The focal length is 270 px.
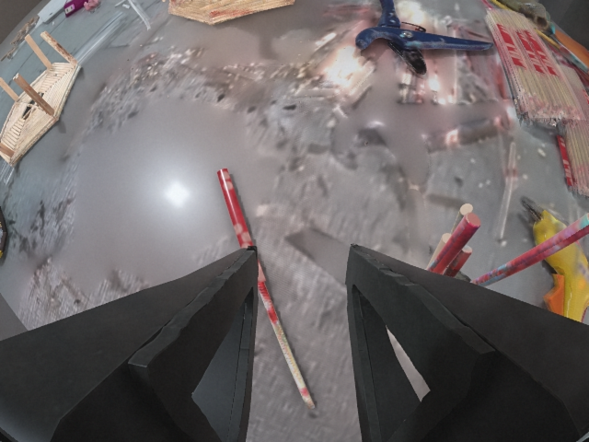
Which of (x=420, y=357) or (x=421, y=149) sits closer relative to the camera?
(x=420, y=357)

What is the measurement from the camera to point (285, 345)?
0.502ft

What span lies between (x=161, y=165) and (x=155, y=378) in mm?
210

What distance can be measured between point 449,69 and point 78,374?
1.063 feet

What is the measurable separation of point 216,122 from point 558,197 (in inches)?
12.91

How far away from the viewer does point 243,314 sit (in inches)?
2.89

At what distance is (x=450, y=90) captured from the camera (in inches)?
8.38

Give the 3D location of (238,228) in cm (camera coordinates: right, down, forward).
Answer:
(-3.6, 0.5, 17.5)

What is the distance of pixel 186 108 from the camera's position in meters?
0.217

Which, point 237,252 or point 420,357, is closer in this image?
point 420,357

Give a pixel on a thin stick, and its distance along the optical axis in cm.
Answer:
[261,288], 16.4 cm

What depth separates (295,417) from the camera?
0.469ft

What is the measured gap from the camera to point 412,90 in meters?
0.213

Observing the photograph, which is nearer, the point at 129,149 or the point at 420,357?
the point at 420,357

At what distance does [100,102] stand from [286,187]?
242 millimetres

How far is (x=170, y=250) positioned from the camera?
179 millimetres

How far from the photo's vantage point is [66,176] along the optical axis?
206 millimetres

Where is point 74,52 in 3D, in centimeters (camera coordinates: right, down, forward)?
(-36.2, -27.6, 28.3)
